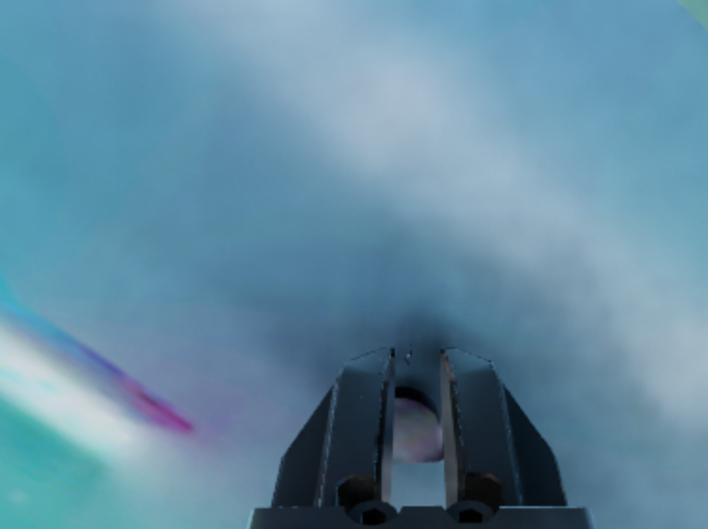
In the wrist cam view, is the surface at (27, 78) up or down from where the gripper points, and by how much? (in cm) up by 5.6 centimeters
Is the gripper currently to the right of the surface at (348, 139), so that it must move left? yes
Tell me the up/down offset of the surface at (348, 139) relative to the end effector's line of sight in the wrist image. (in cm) up by 4.5 centimeters
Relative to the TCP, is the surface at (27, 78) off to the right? no
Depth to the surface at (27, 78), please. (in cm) 14.5 centimeters
